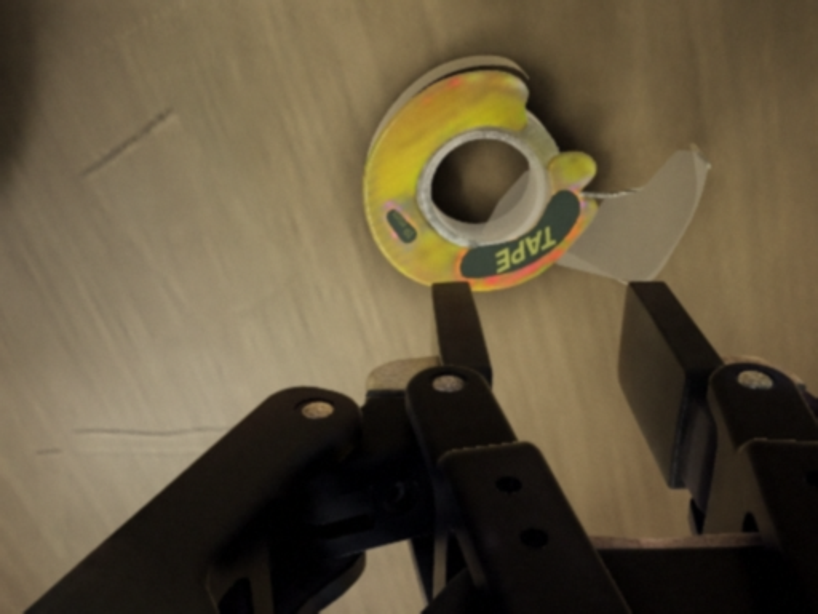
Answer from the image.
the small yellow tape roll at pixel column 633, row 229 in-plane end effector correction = 2.8 cm to the right, then 0.3 cm up.
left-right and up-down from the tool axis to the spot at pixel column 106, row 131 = 9.7 cm to the left, then 2.4 cm up.
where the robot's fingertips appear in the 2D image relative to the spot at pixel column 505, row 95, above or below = Below.
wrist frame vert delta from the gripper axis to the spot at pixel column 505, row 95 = 3.5 cm up.
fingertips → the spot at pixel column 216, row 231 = 9.4 cm.
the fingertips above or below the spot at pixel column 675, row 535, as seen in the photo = Above.
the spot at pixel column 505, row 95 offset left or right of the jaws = 0.4 cm to the left.
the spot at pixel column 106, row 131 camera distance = 21.3 cm.
